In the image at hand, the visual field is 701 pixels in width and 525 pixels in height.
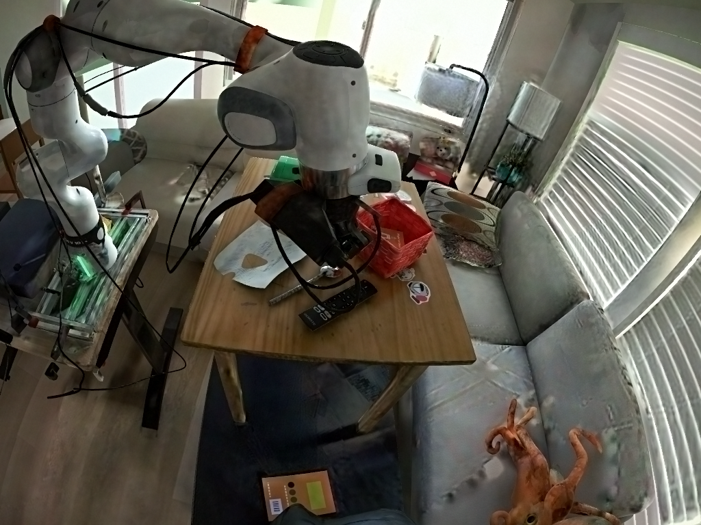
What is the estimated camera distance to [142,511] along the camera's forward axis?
0.727m

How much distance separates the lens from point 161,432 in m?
0.994

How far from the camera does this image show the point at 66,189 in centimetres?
48.5

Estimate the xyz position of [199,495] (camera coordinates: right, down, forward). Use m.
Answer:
(-0.417, 0.646, 0.607)

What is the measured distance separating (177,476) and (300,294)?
106.9 cm

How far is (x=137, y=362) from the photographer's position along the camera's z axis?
1169 millimetres

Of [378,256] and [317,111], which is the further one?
[378,256]

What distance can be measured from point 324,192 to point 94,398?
58.16 inches

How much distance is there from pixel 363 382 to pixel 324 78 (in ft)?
3.115

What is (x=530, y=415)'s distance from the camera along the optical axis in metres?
0.818

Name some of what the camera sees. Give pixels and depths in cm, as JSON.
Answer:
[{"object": "patterned cushion", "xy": [461, 210], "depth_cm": 161.2}, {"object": "white paper", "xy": [263, 238], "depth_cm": 60.3}, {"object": "shelf lamp", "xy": [537, 104], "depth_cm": 153.0}, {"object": "arc lamp", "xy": [445, 90], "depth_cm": 149.2}]

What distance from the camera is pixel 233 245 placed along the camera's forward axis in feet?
1.859

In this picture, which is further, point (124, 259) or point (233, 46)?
point (124, 259)

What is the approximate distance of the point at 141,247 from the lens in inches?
33.26

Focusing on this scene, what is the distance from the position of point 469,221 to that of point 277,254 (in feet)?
4.313

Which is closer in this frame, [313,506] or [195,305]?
[195,305]

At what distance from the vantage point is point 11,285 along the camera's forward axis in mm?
517

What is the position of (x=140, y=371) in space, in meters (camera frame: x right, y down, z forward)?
(-0.982, 0.511, 1.146)
